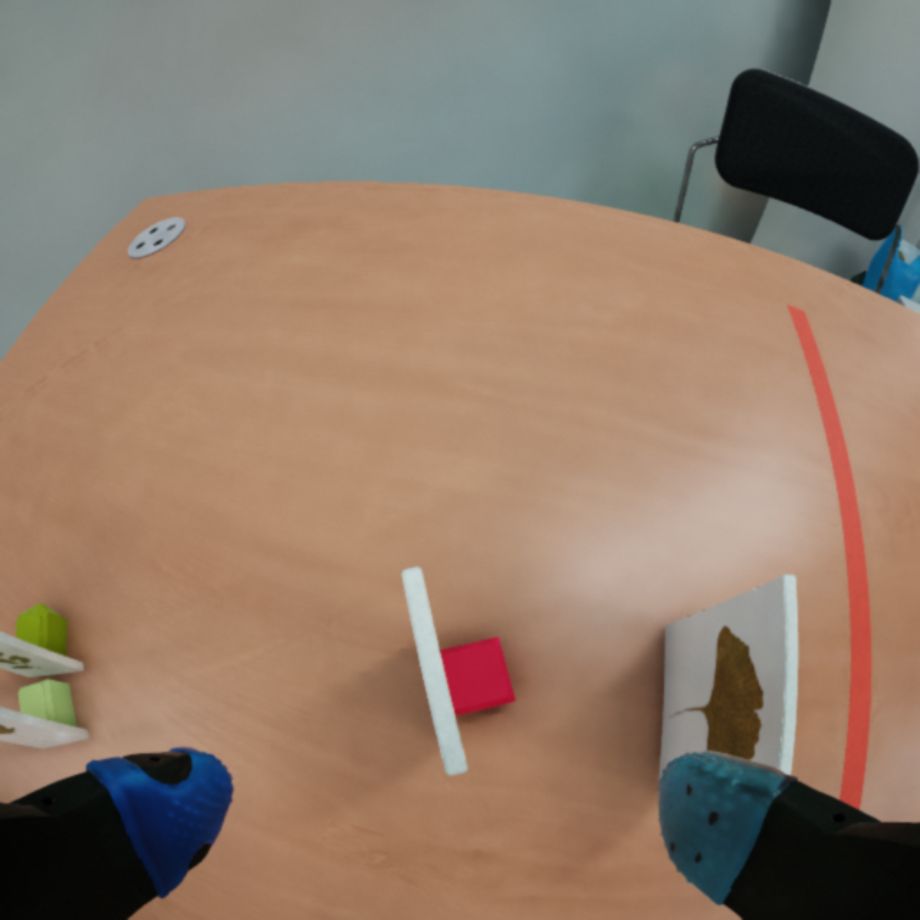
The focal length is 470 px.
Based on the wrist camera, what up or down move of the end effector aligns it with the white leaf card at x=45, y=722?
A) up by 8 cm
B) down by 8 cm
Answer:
B
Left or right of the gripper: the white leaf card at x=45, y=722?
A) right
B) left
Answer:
B
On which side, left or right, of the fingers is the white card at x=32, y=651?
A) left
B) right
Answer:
A
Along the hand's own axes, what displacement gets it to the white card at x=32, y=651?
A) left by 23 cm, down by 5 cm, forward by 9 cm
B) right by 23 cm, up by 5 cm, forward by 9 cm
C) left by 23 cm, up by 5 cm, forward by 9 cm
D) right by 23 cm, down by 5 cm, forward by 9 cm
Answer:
A
